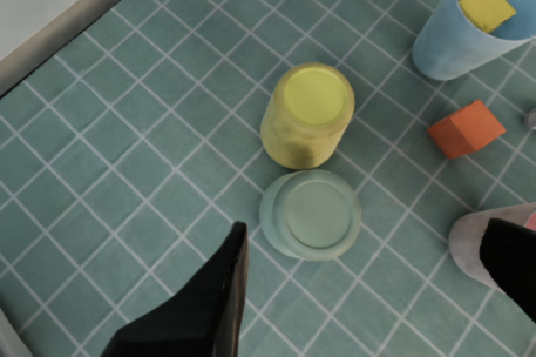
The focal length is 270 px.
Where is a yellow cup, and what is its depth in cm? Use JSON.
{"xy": [294, 136], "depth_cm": 19.3}
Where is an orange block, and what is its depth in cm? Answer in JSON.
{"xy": [475, 128], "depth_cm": 23.5}
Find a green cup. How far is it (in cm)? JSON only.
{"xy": [307, 213], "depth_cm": 17.2}
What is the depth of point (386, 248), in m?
0.246
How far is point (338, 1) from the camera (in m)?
0.304
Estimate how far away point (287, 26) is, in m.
0.296
